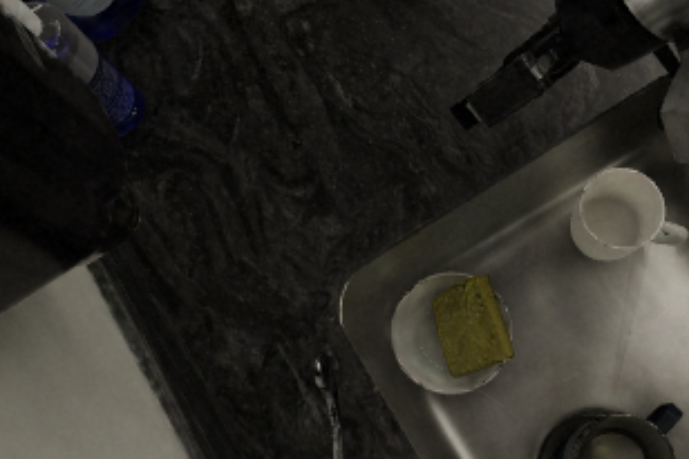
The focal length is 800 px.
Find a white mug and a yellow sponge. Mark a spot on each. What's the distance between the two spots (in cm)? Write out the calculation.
White mug: pixel (607, 229), depth ≈ 83.2 cm
Yellow sponge: pixel (468, 348), depth ≈ 77.4 cm
Difference in the image plane ≈ 18.7 cm
Depth difference = 83.2 - 77.4 = 5.8 cm
Straight-line distance = sqrt(difference in the image plane^2 + depth difference^2) = sqrt(18.7^2 + 5.8^2) = 19.6 cm
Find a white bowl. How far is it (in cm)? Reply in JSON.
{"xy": [417, 307], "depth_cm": 81.3}
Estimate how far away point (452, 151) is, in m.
0.72
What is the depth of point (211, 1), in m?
0.77
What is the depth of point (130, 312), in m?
0.60
